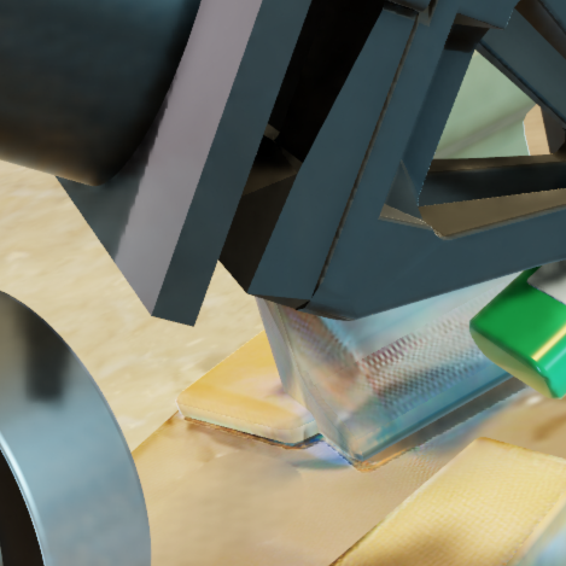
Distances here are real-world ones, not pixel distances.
1. What's the as-the-crow-flies distance from the point at (450, 136) to the point at (414, 40)?
approximately 25.7 centimeters
2. What's the as-the-crow-flies distance from the point at (375, 58) to the point at (254, 365)?
approximately 32.4 centimeters
3. What's the as-the-crow-flies distance from the point at (258, 553) to the point at (150, 237)?
approximately 26.7 centimeters
